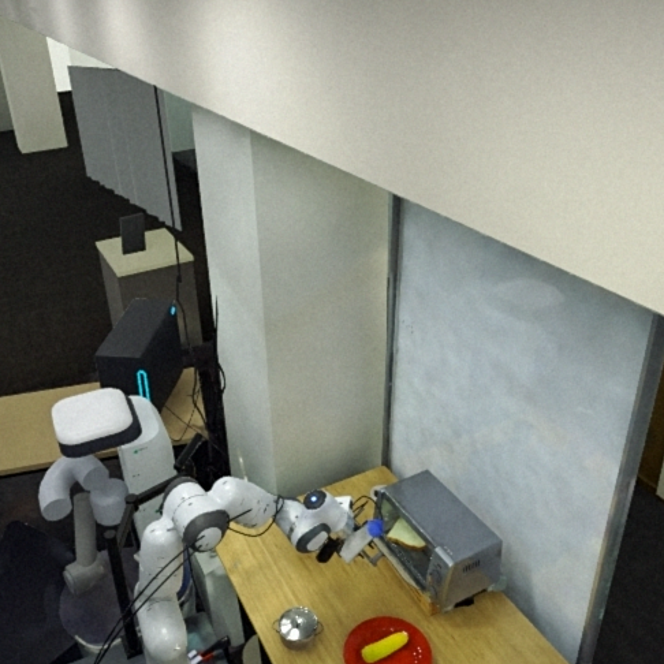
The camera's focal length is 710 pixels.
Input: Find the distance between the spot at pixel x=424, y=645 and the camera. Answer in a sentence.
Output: Relative to the camera, the spot at pixel x=424, y=645 sits at a depth of 7.0 feet.
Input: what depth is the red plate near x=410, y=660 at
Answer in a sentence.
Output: In this image, the depth of the red plate near x=410, y=660 is roughly 7.0 feet.
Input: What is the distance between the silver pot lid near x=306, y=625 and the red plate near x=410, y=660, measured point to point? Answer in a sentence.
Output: In the real scene, the silver pot lid near x=306, y=625 and the red plate near x=410, y=660 are separated by 1.0 feet, point to point.
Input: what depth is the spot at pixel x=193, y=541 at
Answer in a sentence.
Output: By my estimate, the spot at pixel x=193, y=541 is 5.6 feet from the camera.
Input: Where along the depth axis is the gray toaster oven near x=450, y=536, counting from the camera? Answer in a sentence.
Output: The depth of the gray toaster oven near x=450, y=536 is 7.2 feet.
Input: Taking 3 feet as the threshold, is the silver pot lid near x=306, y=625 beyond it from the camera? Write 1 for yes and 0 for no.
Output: 1
